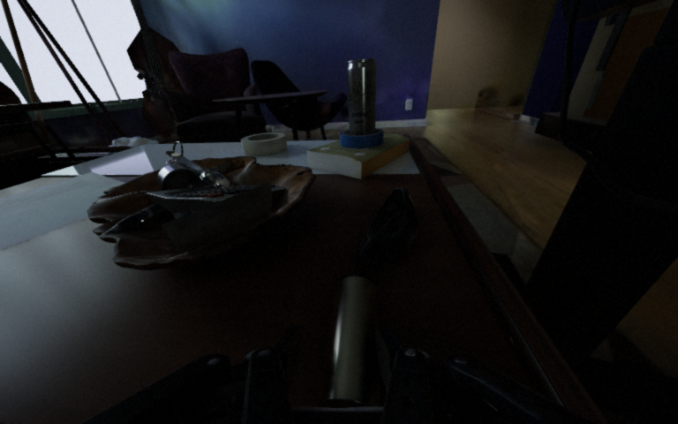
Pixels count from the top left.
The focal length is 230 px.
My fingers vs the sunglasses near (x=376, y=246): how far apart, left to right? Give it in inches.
Right: 1.4 in
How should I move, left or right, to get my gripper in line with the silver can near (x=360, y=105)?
Right
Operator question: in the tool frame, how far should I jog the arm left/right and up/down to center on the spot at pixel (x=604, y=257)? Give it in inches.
Right: 11.2 in, up: 1.7 in
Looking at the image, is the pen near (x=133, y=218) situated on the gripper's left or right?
Left
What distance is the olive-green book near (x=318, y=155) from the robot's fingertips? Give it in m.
0.380 m
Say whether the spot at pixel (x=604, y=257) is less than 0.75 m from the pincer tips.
Yes
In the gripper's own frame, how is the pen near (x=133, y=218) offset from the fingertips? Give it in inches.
Left: 8.8 in, up: 3.4 in, forward: 3.9 in
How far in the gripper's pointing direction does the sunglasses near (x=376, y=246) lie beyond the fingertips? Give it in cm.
6.9 cm
